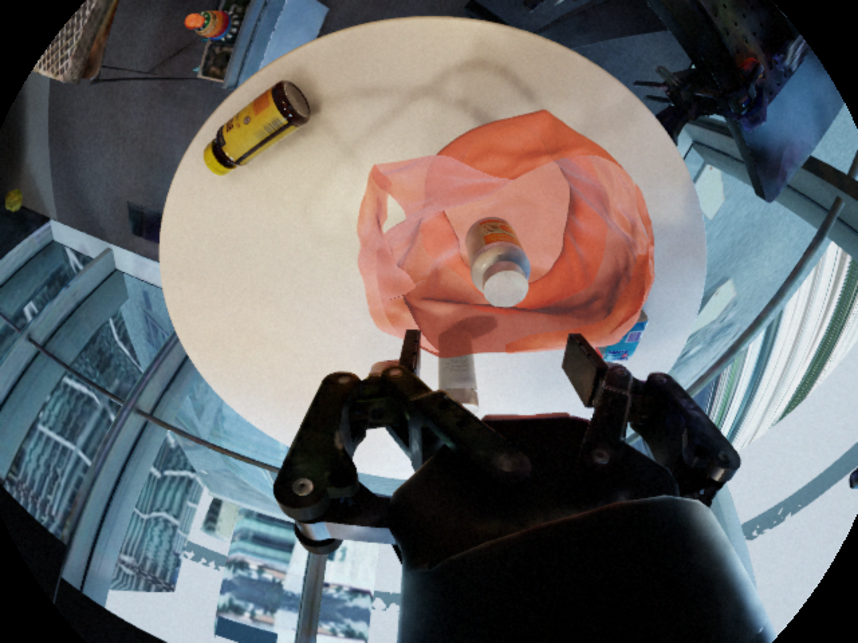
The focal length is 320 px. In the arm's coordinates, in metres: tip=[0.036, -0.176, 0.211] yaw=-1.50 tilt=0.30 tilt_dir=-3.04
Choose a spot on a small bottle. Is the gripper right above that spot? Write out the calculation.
Small bottle: pixel (492, 236)
Going straight down, the gripper lands at: (464, 207)
Error right in the image ≈ 0.021 m
Error up in the image ≈ -0.009 m
Image right, in the arm's axes = (cos(yaw), sin(yaw)) = (cos(-1.50), sin(-1.50)) = (0.071, -0.997)
Image up, in the arm's axes = (-sin(yaw), cos(yaw)) = (0.997, 0.071)
Move = error right × image right + error up × image up = 0.021 × (0.071, -0.997) + (-0.009) × (0.997, 0.071) = (-0.007, -0.022) m
Target = tip + move = (0.036, -0.176) + (-0.007, -0.022) = (0.029, -0.198) m
Distance to move = √((-0.007)² + (-0.022)²) = 0.023 m
Lined up (within 0.02 m)? 0.023 ≥ 0.02, so no
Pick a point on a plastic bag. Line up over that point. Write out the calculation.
Plastic bag: pixel (523, 160)
Going straight down, the gripper lands at: (464, 207)
Error right in the image ≈ 0.025 m
Error up in the image ≈ 0.076 m
Image right, in the arm's axes = (cos(yaw), sin(yaw)) = (cos(-1.50), sin(-1.50)) = (0.071, -0.997)
Image up, in the arm's axes = (-sin(yaw), cos(yaw)) = (0.997, 0.071)
Move = error right × image right + error up × image up = 0.025 × (0.071, -0.997) + 0.076 × (0.997, 0.071) = (0.078, -0.020) m
Target = tip + move = (0.036, -0.176) + (0.078, -0.020) = (0.114, -0.196) m
Distance to move = √(0.078² + (-0.020)²) = 0.081 m
Already lined up (within 0.02 m)? 0.081 ≥ 0.02, so no
